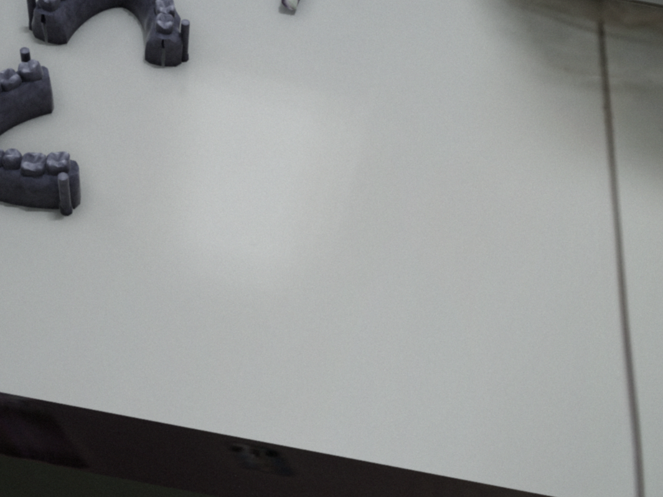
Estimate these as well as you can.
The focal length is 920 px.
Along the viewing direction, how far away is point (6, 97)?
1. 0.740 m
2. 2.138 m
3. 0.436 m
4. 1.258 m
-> 3.
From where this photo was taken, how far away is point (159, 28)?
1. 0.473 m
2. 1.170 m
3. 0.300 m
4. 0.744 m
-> 1.
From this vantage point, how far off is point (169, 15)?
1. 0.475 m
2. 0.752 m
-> 1.
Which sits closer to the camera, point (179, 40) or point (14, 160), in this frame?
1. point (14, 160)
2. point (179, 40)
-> 1.
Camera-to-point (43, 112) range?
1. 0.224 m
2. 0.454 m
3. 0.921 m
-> 2.
